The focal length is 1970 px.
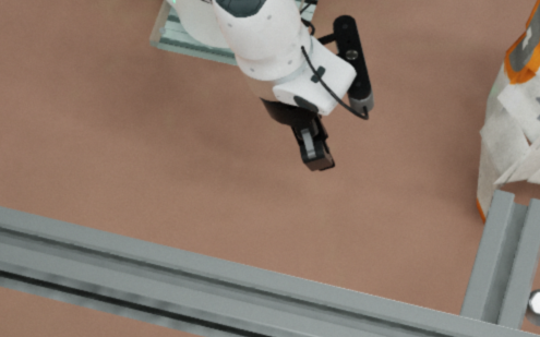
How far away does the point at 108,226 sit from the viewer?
2.621 metres

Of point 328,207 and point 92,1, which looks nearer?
point 328,207

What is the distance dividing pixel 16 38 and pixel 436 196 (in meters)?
0.641

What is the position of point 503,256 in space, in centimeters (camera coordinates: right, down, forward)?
(15.8, 6.0, 132.7)

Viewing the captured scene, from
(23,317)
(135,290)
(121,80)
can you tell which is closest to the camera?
(135,290)

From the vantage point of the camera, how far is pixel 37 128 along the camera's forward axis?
2705mm

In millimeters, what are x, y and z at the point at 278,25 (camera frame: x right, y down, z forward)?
(9, -155, 2128)

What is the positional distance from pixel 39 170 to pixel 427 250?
1.757ft

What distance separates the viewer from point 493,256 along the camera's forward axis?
131.4 cm

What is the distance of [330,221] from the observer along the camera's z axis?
2612 mm

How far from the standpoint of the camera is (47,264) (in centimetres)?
127.5

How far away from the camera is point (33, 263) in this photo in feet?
4.187

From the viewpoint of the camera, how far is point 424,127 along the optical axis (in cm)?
268.4

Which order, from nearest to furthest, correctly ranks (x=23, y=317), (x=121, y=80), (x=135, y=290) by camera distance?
(x=135, y=290)
(x=23, y=317)
(x=121, y=80)

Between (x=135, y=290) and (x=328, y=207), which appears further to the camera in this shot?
(x=328, y=207)

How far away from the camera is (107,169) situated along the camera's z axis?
8.749 ft

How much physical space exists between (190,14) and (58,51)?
19.7 centimetres

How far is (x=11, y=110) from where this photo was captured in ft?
8.929

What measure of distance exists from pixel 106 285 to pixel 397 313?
0.188m

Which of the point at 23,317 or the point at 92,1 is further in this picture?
the point at 92,1

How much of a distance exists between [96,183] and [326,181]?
12.21 inches

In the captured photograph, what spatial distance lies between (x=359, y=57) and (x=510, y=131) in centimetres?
24.5

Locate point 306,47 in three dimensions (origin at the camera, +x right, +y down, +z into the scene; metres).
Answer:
(0.040, -0.135, 2.197)
